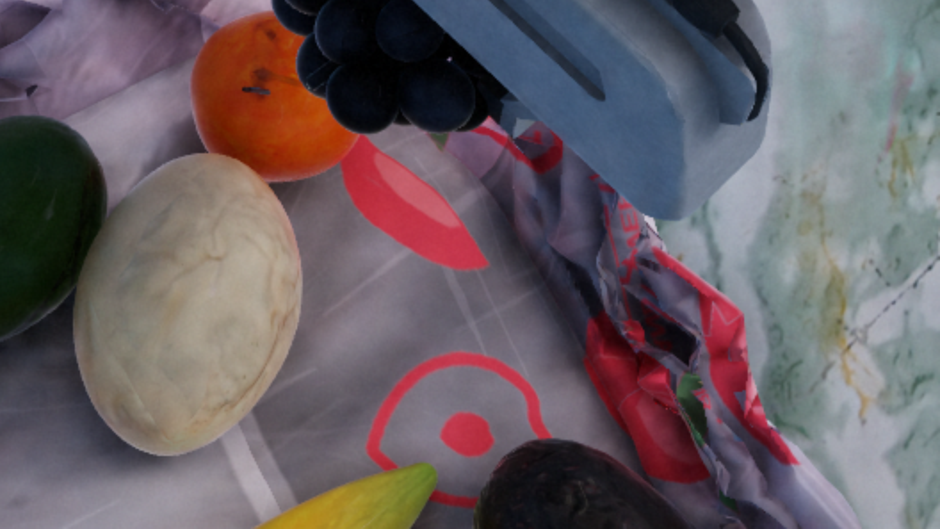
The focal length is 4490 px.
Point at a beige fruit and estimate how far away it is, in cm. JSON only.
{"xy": [150, 346], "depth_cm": 127.5}
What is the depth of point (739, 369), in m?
1.30
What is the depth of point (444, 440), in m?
1.33
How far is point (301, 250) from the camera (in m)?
1.35
